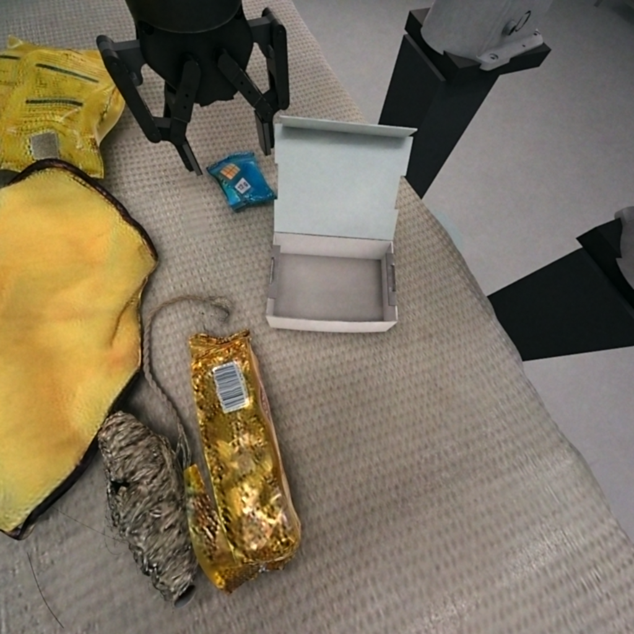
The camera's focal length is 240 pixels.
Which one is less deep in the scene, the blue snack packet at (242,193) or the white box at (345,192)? The white box
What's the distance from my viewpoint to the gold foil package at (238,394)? ~19.1 cm
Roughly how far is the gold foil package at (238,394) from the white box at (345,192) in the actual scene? ~21.3 cm
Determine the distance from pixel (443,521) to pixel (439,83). ~64.1 cm
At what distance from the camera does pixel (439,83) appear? ~42.1 cm
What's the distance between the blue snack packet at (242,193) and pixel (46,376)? ~26.1 cm
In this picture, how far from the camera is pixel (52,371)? ~19.8 cm
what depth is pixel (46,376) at ~19.5 cm
